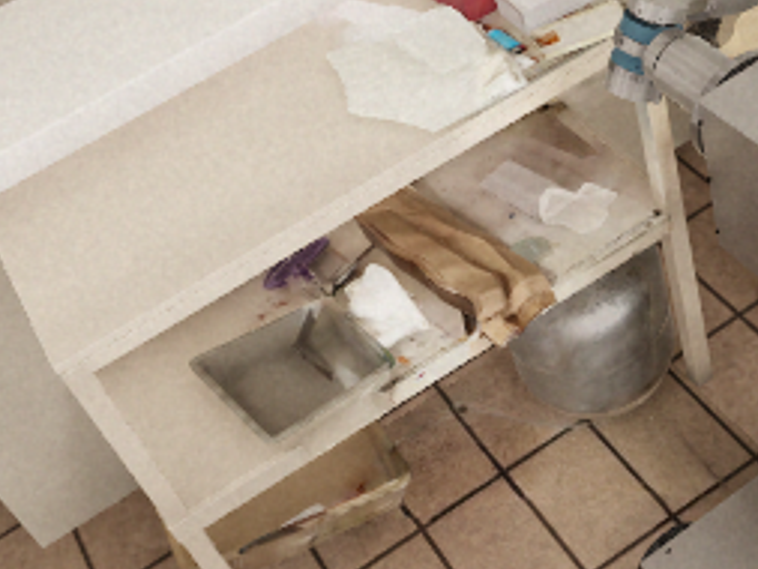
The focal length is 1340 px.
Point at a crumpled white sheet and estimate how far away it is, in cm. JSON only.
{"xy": [456, 70], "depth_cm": 237.0}
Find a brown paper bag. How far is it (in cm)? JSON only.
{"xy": [513, 288], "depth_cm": 263.3}
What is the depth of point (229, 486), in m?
2.530
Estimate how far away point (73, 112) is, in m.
2.549
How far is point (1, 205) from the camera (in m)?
2.502
